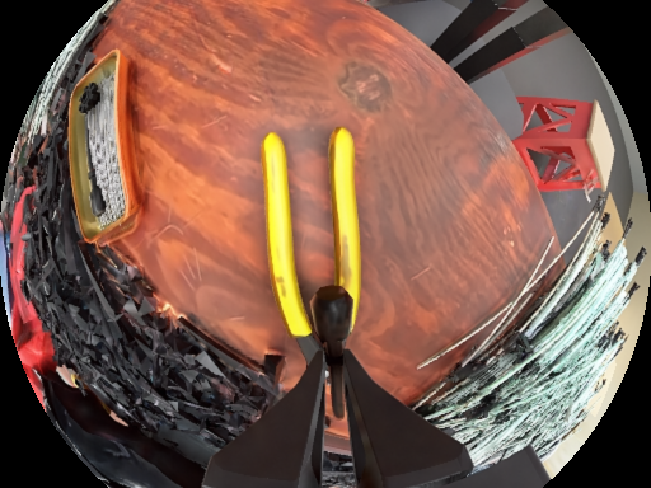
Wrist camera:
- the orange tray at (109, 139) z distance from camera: 3.8 inches.
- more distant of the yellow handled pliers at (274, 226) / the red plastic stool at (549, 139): The red plastic stool.
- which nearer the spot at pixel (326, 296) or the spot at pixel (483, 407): The spot at pixel (326, 296).
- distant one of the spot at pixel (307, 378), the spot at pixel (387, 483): The spot at pixel (307, 378).
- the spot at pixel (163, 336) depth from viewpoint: 5.0 inches.
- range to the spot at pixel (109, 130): 3.8 inches.
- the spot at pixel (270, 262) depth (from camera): 4.8 inches.
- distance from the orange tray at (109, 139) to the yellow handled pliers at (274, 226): 5.8 inches.
